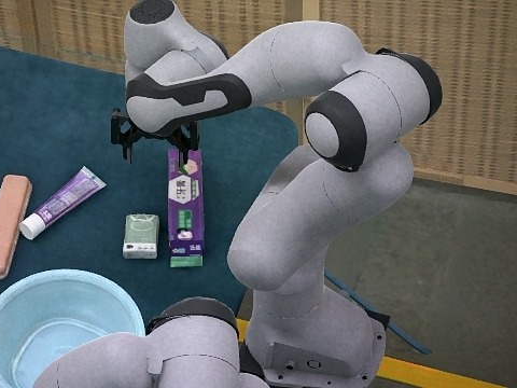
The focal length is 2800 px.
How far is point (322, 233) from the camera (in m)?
4.11
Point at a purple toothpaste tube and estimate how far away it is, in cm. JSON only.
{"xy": [73, 194], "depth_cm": 466.1}
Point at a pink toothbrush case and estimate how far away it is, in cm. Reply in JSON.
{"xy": [3, 227], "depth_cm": 462.4}
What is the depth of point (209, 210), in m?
4.66
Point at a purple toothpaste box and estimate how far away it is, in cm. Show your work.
Location: (185, 209)
Edge pixels: (168, 208), (203, 208)
Size in the image = 203 - 168 = 35 px
Actual size ≈ 5.8 cm
Depth = focal length · actual size / size in the image = 2800 · 5.8 / 35 = 464.0 cm
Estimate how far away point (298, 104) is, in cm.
544.2
